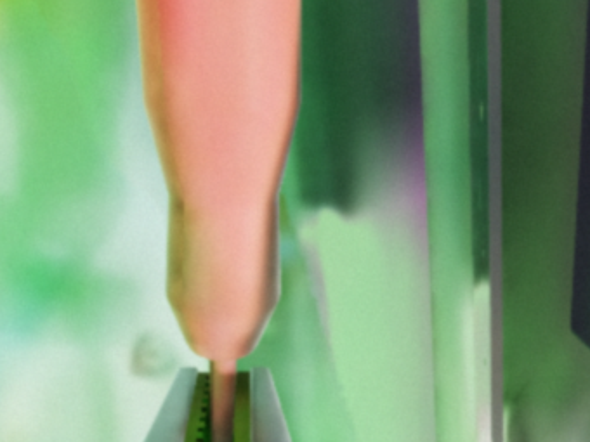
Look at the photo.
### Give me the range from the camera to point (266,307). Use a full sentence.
From the viewpoint of this photo, point (266,307) is 4.7 inches away.

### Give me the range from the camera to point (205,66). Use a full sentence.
From the viewpoint of this photo, point (205,66) is 4.0 inches away.

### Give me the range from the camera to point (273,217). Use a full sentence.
From the viewpoint of this photo, point (273,217) is 4.6 inches away.

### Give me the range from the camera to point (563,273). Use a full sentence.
From the viewpoint of this photo, point (563,273) is 6.2 inches away.

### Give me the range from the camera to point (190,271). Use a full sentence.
From the viewpoint of this photo, point (190,271) is 4.6 inches away.

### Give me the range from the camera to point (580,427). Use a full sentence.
From the viewpoint of this photo, point (580,427) is 7.0 inches away.

